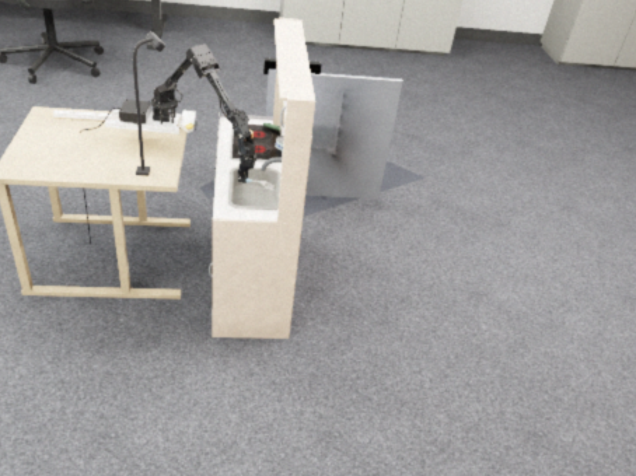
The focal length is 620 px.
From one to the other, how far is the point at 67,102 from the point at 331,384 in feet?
7.981

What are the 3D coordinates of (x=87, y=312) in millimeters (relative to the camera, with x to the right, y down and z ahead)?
(-856, 279, 2287)

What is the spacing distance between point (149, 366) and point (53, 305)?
479 millimetres

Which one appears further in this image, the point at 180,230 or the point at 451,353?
the point at 180,230

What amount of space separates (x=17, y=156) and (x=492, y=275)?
6.399ft

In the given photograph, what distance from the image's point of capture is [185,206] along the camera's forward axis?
2.892 meters

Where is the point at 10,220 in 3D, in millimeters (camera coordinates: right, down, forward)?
(-1053, -59, 2118)

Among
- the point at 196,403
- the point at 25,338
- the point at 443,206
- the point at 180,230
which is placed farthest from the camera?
the point at 443,206

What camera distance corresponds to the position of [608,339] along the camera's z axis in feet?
8.129

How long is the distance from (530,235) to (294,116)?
1704 millimetres

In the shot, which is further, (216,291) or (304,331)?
(304,331)

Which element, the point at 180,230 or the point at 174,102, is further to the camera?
the point at 180,230

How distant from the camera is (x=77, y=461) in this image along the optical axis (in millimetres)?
1807

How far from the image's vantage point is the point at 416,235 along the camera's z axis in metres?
2.905

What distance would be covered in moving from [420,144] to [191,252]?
1641 mm

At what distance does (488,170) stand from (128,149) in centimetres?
206.1

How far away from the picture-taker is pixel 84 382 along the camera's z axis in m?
2.034

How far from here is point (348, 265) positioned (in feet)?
8.778

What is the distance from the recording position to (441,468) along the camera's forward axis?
1920mm

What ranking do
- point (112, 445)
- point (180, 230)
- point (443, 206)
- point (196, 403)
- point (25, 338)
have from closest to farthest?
point (112, 445) → point (196, 403) → point (25, 338) → point (180, 230) → point (443, 206)

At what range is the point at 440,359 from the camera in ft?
7.522

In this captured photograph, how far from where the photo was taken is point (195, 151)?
329.6 centimetres

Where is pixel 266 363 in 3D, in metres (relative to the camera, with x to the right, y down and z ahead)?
(-0.182, 0.447, 2.186)
